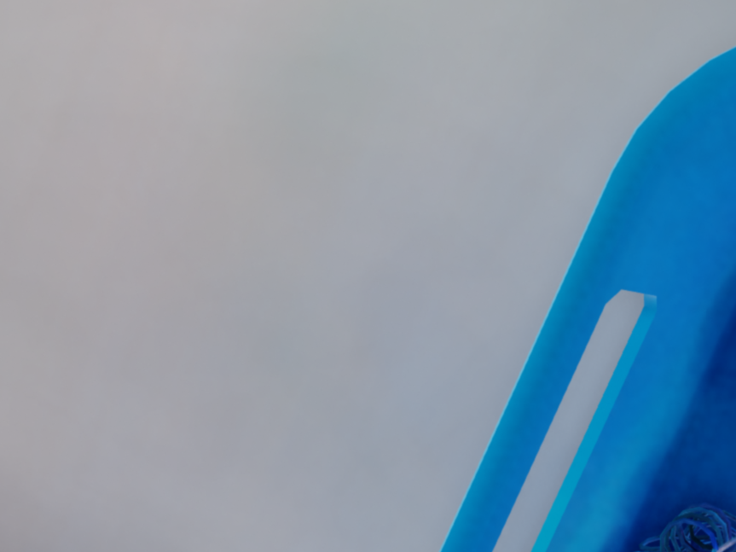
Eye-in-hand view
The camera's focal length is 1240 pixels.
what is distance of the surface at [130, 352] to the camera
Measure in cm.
It's 20.1 centimetres away.
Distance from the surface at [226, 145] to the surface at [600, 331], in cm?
6.5 centimetres
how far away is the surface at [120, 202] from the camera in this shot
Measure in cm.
That's 20.1 centimetres.
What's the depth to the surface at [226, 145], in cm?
19.6 centimetres or so.
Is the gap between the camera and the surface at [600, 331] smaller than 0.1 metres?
nope
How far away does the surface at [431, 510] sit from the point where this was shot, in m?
I'd estimate 0.188 metres.
